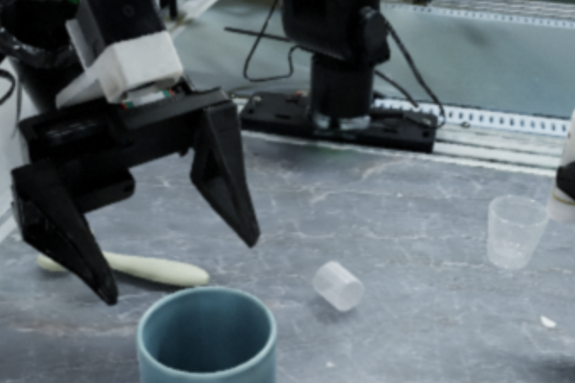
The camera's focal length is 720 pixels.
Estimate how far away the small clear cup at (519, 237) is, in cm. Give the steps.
True size: about 5.6 cm
Edges: (519, 197), (519, 267)
Size in pixels = 267 - 197 = 70 px
Depth = focal length * true size / size in pixels = 720 * 5.6 / 70 = 57.6 cm
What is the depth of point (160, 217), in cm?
60.0
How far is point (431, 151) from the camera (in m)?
0.71
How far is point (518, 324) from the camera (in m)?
0.51
